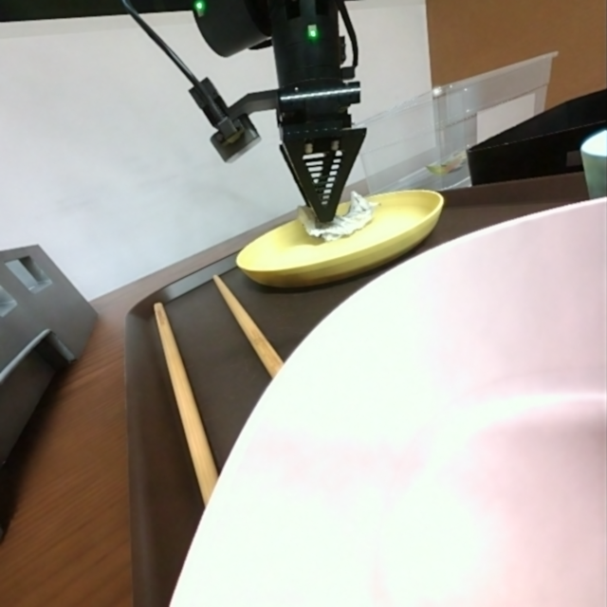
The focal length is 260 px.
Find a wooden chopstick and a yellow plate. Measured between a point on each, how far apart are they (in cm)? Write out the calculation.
Wooden chopstick: at (189, 410), depth: about 11.0 cm
Yellow plate: at (416, 218), depth: about 24.4 cm
Difference across the image: about 19.6 cm
Depth difference = 24.4 - 11.0 = 13.4 cm
Distance = sqrt(difference across the image^2 + depth difference^2) = sqrt(19.6^2 + 13.4^2) = 23.7 cm
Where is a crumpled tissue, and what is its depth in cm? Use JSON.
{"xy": [345, 224], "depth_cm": 26.8}
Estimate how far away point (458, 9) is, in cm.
66.2
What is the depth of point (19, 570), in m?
0.086
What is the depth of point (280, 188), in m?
0.603
